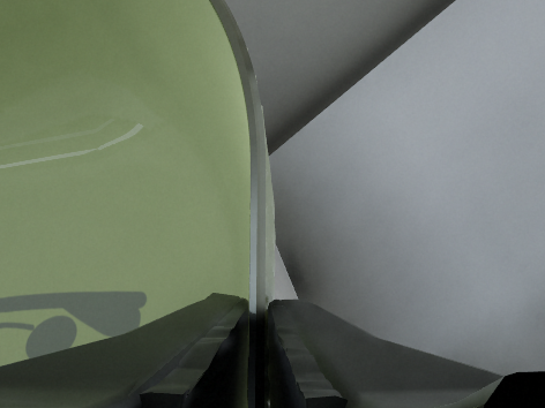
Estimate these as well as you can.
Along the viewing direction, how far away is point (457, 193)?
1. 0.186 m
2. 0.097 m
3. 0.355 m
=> 3
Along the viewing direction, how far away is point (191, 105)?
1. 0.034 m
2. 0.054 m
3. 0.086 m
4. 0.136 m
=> 4
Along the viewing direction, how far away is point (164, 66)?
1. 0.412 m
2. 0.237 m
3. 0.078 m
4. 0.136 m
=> 4
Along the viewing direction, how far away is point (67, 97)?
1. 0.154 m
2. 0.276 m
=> 1
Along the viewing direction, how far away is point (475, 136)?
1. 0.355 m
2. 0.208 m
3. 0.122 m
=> 1
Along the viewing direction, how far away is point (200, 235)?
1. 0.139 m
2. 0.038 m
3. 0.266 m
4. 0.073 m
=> 1
